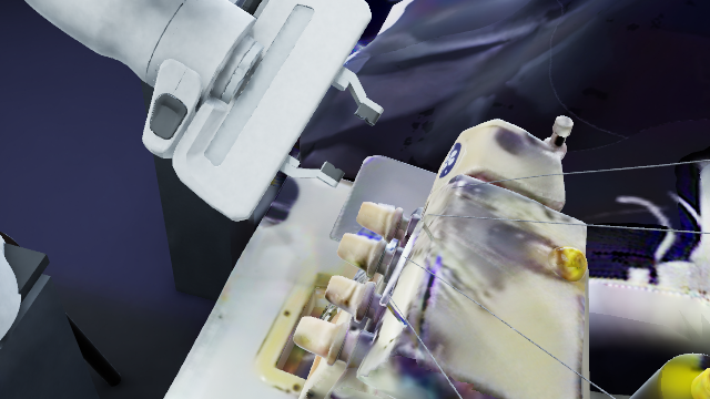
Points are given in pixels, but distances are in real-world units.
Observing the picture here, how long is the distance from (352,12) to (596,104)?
0.298 meters

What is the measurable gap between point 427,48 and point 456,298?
23.95 inches

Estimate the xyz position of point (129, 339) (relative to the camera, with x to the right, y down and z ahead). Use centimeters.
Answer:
(-48.6, 30.2, 146.2)

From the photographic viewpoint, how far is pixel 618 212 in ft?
2.111

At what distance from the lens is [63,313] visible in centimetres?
73.7

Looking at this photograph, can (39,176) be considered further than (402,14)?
Yes

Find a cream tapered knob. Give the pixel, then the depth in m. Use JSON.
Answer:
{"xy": [383, 264], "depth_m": 0.469}

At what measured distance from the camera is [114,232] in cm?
164.9

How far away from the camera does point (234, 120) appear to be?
521 millimetres

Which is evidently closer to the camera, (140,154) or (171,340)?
(171,340)

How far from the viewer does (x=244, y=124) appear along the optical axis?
0.522 m

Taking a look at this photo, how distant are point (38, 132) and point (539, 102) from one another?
154.7 cm

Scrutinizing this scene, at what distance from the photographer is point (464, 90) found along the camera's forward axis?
33.57 inches

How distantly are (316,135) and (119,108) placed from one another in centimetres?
122.6

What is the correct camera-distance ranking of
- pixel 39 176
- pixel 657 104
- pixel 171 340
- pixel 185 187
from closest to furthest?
pixel 657 104
pixel 185 187
pixel 171 340
pixel 39 176

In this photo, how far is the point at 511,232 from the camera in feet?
1.512

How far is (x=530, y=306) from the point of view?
0.422 meters

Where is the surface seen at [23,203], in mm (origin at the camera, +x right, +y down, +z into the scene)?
(-820, 10, 1680)
